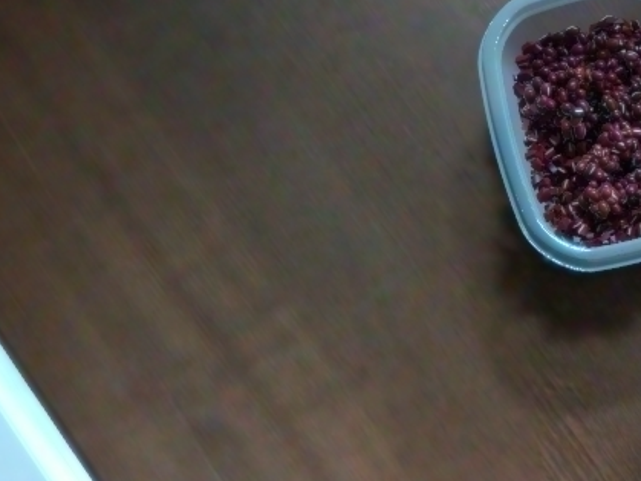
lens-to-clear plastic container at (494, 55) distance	1.89 m.
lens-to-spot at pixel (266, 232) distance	1.96 m.
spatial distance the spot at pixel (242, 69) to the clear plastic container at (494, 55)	0.17 m.
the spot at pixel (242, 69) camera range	1.98 m.
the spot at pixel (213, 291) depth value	1.95 m.
